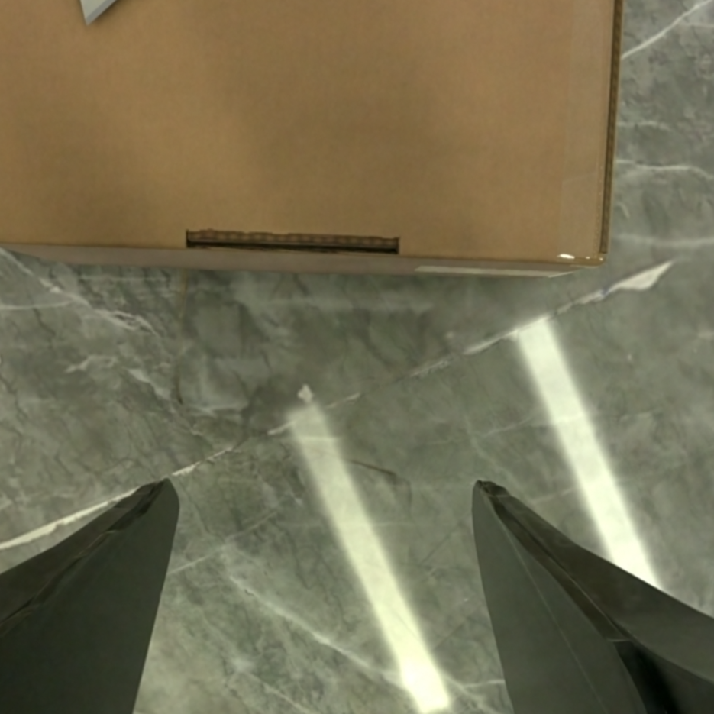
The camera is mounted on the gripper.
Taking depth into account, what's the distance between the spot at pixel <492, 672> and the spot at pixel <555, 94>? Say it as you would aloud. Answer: Nine inches
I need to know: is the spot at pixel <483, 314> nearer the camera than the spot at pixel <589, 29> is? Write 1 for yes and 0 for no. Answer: 0
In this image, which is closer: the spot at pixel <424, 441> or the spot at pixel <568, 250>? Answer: The spot at pixel <568, 250>
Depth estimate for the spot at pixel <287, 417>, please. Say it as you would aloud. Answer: Ten inches
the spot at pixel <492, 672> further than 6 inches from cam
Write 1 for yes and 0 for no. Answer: 1
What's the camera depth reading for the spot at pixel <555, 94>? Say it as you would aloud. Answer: Seven inches
